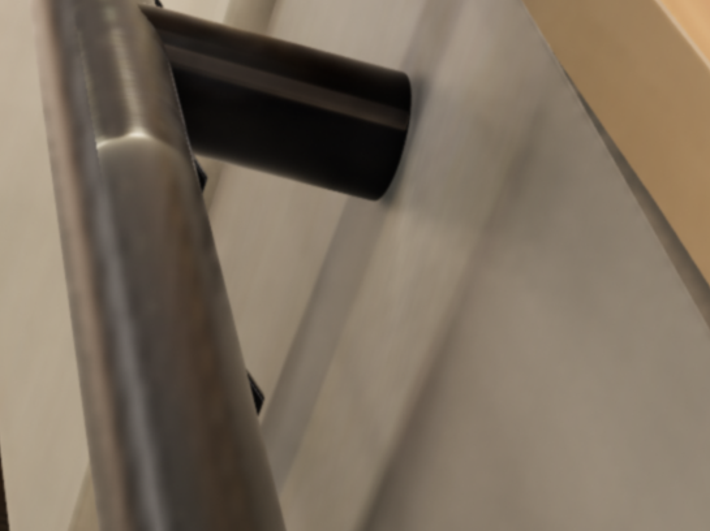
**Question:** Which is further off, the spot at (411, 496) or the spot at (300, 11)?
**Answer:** spot at (300, 11)

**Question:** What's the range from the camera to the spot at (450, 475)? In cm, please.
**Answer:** 32.4

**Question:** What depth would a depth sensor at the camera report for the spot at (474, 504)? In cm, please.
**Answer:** 31.5

